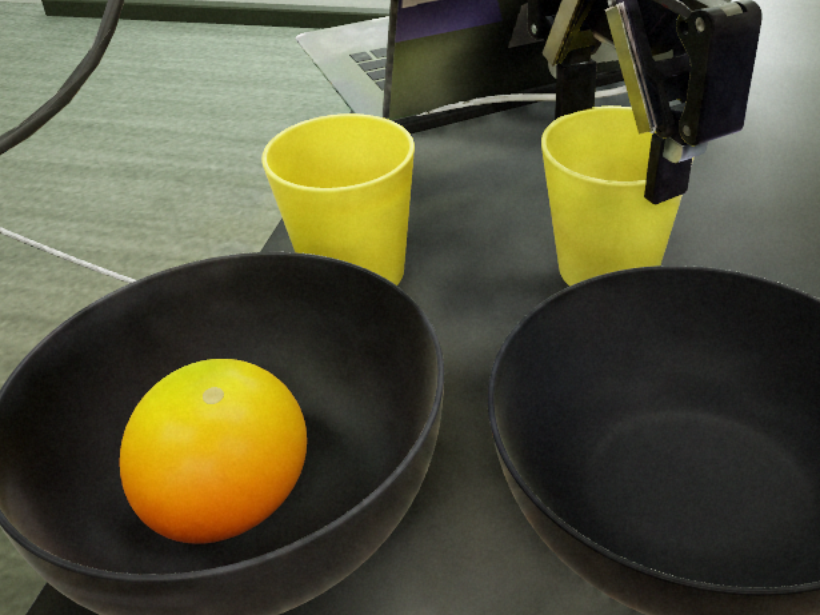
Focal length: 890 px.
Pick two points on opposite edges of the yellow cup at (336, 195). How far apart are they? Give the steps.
True span ≈ 7.0 cm
Edges: (272, 190), (409, 202)
Apparent span = √((409 − 272)² + (202 − 190)²) = 138 px
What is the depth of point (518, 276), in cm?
51.3
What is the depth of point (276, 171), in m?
0.47
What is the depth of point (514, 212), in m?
0.57
